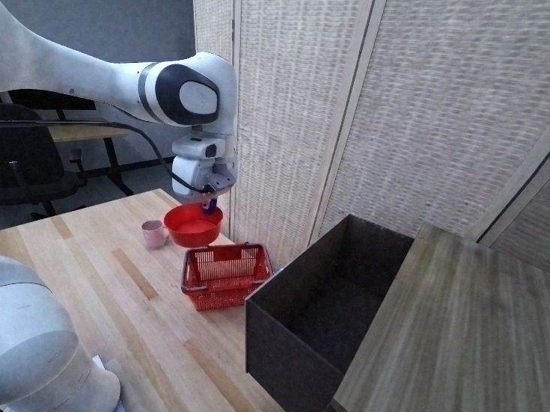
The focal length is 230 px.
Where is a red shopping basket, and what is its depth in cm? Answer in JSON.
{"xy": [227, 250], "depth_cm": 82.8}
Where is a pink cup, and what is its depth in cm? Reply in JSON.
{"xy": [154, 235], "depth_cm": 91.9}
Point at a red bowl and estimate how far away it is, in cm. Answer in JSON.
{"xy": [185, 228], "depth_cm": 51.1}
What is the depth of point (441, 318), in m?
0.281
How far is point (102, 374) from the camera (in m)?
0.496
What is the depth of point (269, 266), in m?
0.752
